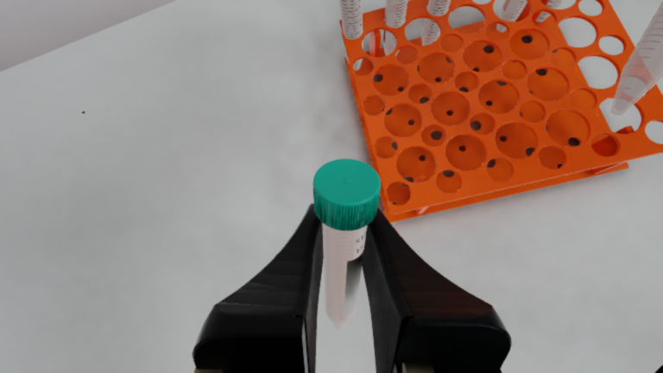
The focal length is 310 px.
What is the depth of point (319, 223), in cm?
11.2
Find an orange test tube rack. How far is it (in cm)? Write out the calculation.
Location: (606, 154)
Opposite edges: (486, 3), (529, 190)
Apparent span = sqrt((529 - 486)^2 + (190 - 3)^2) = 192 px
Actual span ≈ 15.8 cm
Depth = focal length * actual span / apparent span = 310 * 15.8 / 192 = 25.5 cm
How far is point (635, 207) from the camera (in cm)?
25.1
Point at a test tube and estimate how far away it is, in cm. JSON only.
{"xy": [340, 247], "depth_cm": 11.2}
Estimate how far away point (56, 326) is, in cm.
28.7
